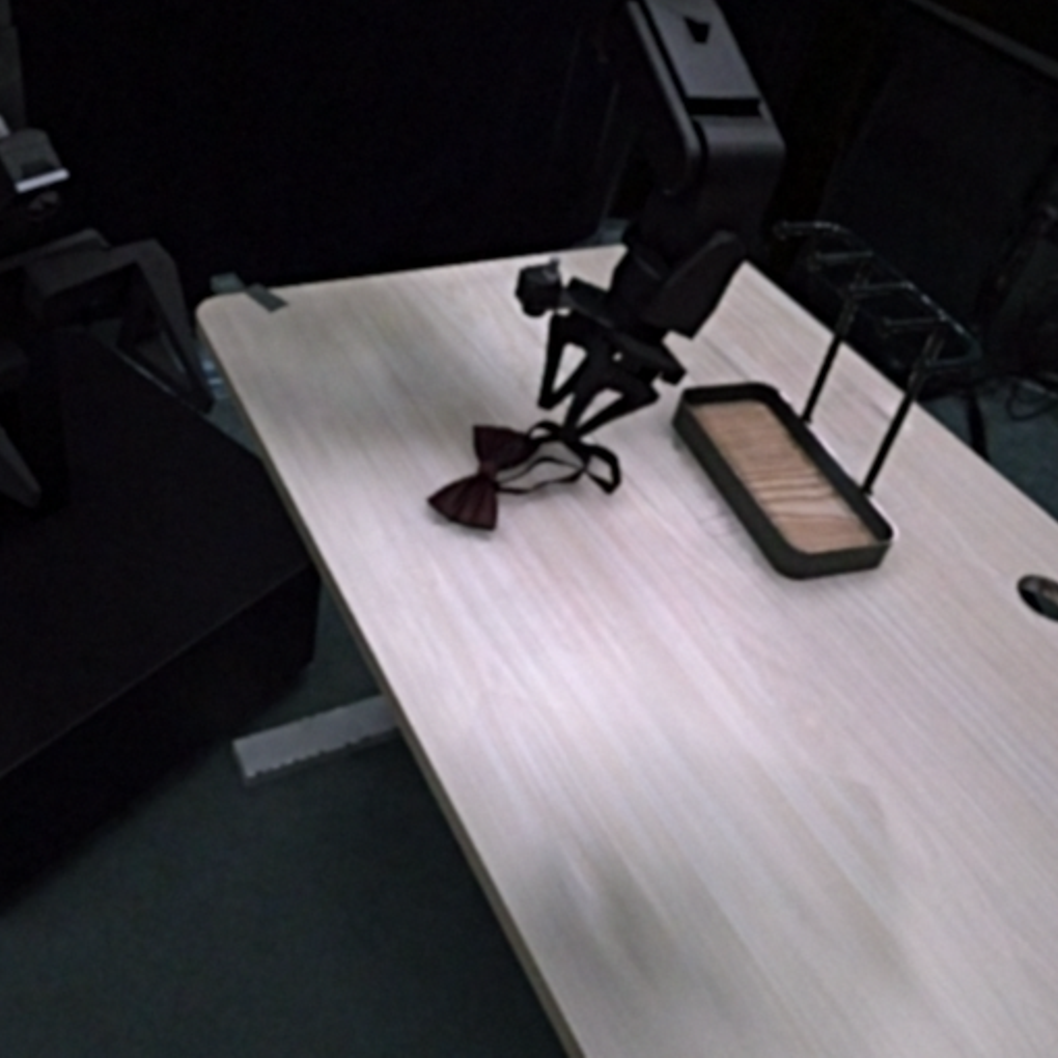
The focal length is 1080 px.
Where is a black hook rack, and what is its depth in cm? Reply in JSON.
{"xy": [791, 509], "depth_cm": 85.7}
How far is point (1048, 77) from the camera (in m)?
1.484
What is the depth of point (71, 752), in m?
1.107
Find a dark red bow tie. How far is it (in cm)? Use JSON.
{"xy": [476, 492], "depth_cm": 80.7}
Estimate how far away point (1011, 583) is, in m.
0.842
